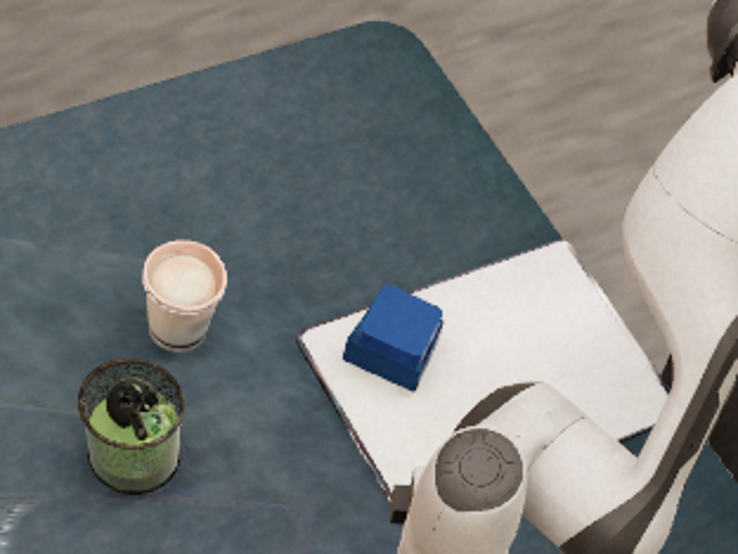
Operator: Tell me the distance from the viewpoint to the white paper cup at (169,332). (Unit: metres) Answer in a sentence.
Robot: Relative to the camera, the white paper cup at (169,332) sits at a depth of 2.45 meters.
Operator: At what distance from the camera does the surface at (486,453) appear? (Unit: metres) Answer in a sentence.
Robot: The estimated depth of the surface at (486,453) from the camera is 2.06 meters.
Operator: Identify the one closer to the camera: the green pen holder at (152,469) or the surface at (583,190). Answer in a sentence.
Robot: Comparing how far the green pen holder at (152,469) and the surface at (583,190) are from the camera, the nearer is the green pen holder at (152,469).
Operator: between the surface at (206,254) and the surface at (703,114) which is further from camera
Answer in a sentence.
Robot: In terms of distance to the camera, between the surface at (206,254) and the surface at (703,114) the larger belongs to the surface at (206,254).
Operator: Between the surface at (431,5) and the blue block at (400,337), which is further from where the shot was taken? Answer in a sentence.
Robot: Of the blue block at (400,337) and the surface at (431,5), the one farther from the camera is the surface at (431,5).
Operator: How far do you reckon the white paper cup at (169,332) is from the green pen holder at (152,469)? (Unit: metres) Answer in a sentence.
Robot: The white paper cup at (169,332) and the green pen holder at (152,469) are 0.15 meters apart.
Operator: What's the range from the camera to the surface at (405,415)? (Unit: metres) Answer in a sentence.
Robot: The picture puts the surface at (405,415) at a depth of 2.47 meters.
